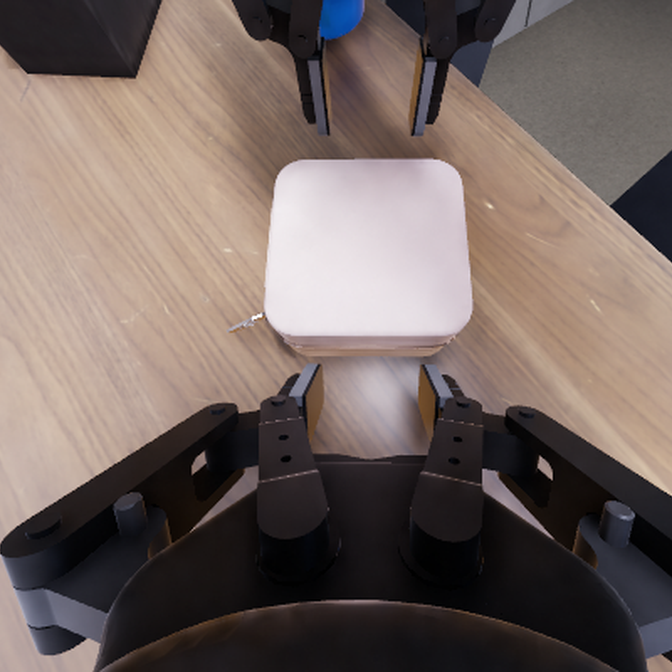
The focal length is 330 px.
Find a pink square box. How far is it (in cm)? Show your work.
Pixel: (372, 257)
Edges: (267, 257), (468, 257)
Size in the image = 468 - 267 = 201 px
Actual size ≈ 9.6 cm
Distance from the camera = focal length × actual size / size in the image = 330 × 9.6 / 201 = 15.8 cm
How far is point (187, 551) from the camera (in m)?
0.059
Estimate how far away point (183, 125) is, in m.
0.243
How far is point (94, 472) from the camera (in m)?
0.181
